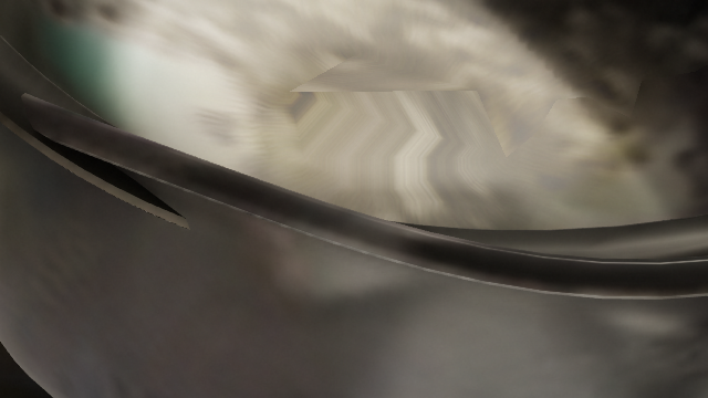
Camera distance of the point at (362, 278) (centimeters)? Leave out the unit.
38.4
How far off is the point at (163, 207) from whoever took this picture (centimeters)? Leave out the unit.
39.7
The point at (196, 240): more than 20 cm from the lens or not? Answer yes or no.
Yes
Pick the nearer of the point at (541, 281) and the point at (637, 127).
point at (541, 281)
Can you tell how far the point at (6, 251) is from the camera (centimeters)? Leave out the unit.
43.4
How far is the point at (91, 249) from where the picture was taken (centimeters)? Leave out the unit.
41.4
